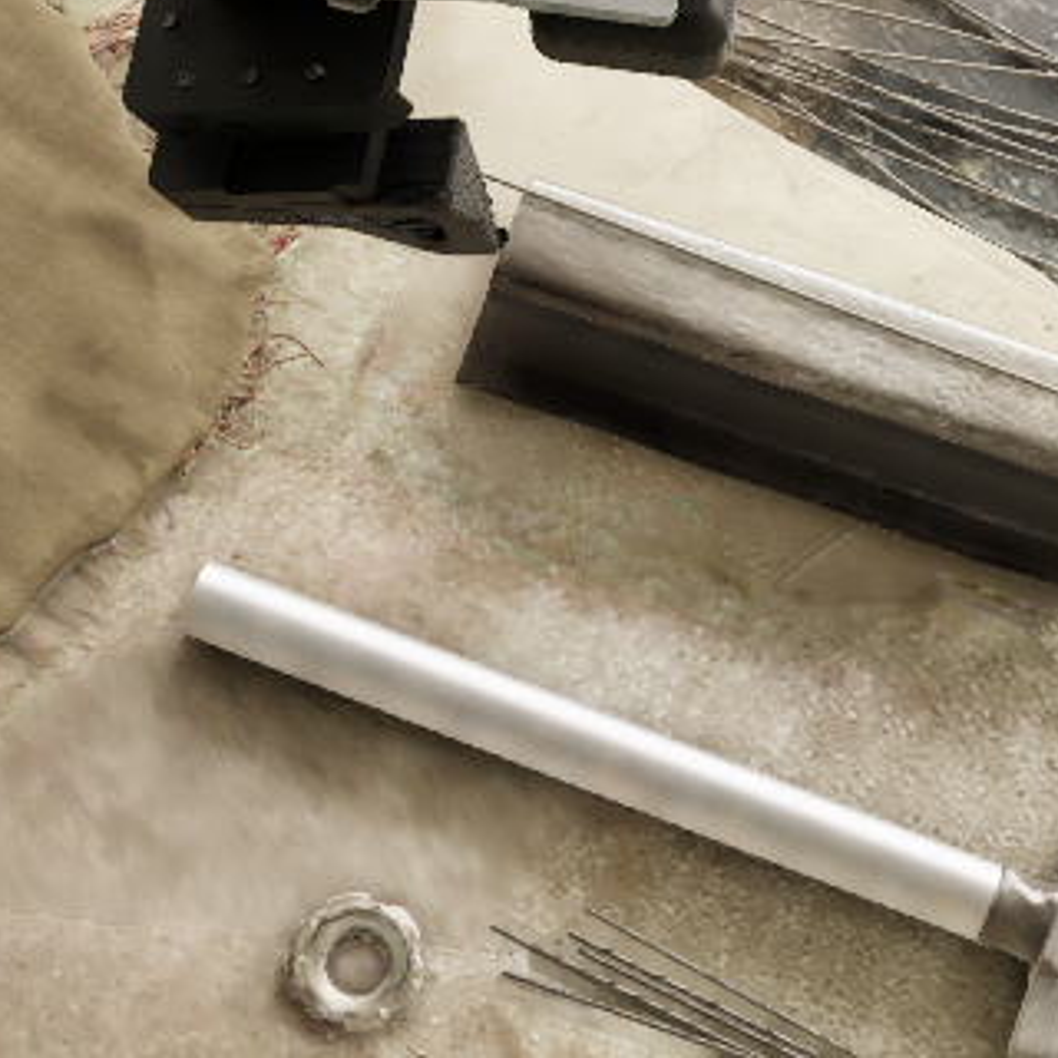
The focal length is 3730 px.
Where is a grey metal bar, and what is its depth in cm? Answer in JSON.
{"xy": [662, 355], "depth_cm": 117.6}
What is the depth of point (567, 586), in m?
1.154
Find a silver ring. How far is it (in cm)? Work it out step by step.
Pixel: (371, 914)
Edges: (294, 937), (419, 986)
Size in pixels = √((419 − 294)² + (986 − 937)²) = 134 px
Physical size ≈ 3.9 cm
Distance = focal length × physical size / size in pixels = 3730 × 3.9 / 134 = 108.6 cm
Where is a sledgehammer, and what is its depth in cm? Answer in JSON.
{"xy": [980, 897], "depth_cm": 109.9}
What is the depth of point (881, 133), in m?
1.353
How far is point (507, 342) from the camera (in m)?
1.177
